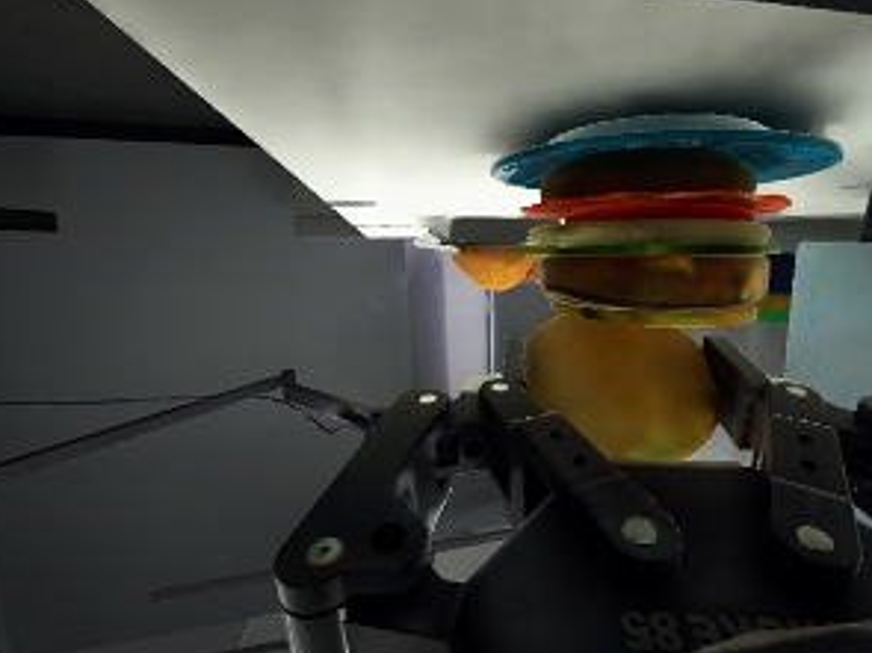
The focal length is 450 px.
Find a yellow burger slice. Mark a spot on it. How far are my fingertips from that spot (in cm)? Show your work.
Where the fingertips would meet: at (612, 356), depth ~ 16.9 cm
Yellow burger slice: at (716, 314), depth ~ 11.4 cm
Forward = object depth - fingertip depth = 11.4 - 16.9 = -5.5 cm
Right of the fingertips ~ 1.4 cm
Down from the fingertips ~ -1.5 cm
Total distance = sqrt(forward**2 + right**2 + down**2) = sqrt((-5.5)**2 + 1.4**2 + (-1.5)**2) = 5.9 cm
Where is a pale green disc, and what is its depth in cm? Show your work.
Pixel: (625, 234)
Edge pixels: (529, 234), (771, 231)
Apparent span = sqrt((771 - 529)**2 + (234 - 231)**2) = 242 px
True span ~ 6.5 cm
Depth = focal length * true span / apparent span = 450 * 6.5 / 242 = 12.1 cm
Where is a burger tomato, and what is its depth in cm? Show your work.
Pixel: (637, 208)
Edge pixels: (520, 208), (792, 204)
Apparent span = sqrt((792 - 520)**2 + (208 - 204)**2) = 272 px
True span ~ 7.3 cm
Depth = focal length * true span / apparent span = 450 * 7.3 / 272 = 12.1 cm
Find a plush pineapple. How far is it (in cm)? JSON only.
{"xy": [486, 258], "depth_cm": 45.1}
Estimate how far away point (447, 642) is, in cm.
6.6
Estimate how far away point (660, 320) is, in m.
0.115
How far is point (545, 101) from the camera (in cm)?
10.3
